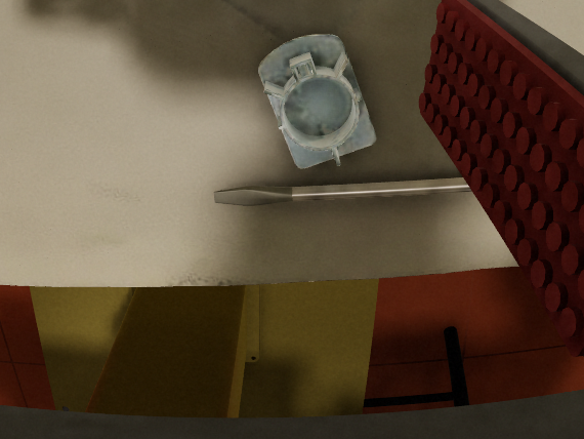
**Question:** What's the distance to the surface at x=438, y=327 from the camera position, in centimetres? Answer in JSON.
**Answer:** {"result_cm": 125.2}

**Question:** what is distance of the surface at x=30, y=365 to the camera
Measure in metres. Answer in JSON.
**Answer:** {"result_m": 1.311}

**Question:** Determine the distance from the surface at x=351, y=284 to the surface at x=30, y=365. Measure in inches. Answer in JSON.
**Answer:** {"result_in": 32.6}

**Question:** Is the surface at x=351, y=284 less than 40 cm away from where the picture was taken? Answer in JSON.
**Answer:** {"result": false}

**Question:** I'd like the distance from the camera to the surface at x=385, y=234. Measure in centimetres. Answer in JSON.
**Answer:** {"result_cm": 23.1}

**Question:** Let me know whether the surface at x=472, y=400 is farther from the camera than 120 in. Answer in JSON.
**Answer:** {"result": false}

